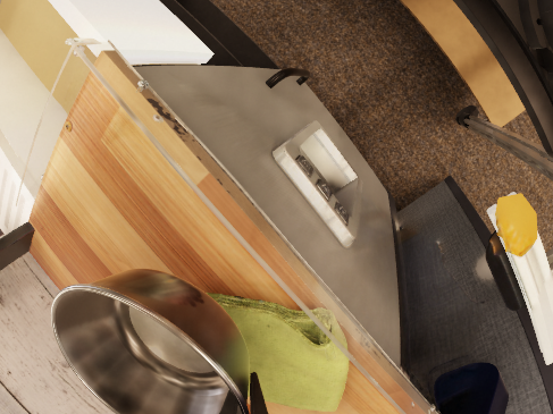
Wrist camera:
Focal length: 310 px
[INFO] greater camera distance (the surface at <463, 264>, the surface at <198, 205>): surface at <463, 264>
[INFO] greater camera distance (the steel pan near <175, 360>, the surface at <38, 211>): surface at <38, 211>
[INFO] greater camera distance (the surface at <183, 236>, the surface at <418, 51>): surface at <418, 51>
